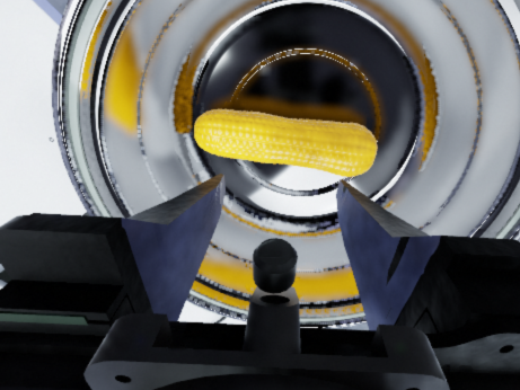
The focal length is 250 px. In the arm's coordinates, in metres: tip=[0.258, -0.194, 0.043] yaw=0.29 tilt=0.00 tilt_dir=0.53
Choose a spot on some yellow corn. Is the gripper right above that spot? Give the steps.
Yellow corn: pixel (322, 138)
Where the gripper would land: (284, 155)
Error right in the picture ~ 0.025 m
Error up in the picture ~ 0.014 m
Picture right, in the arm's axes = (cos(yaw), sin(yaw)) = (cos(0.29), sin(0.29)) = (0.958, 0.286)
Picture up, in the arm's axes = (-sin(yaw), cos(yaw)) = (-0.286, 0.958)
Move = error right * picture right + error up * picture up = 0.025 * (0.958, 0.286) + 0.014 * (-0.286, 0.958) = (0.020, 0.021) m
Goal = tip + move = (0.258, -0.194) + (0.020, 0.021) = (0.278, -0.173) m
Distance to move = sqrt(0.020**2 + 0.021**2) = 0.029 m
Lined up (within 0.02 m)? 0.029 >= 0.02, so no
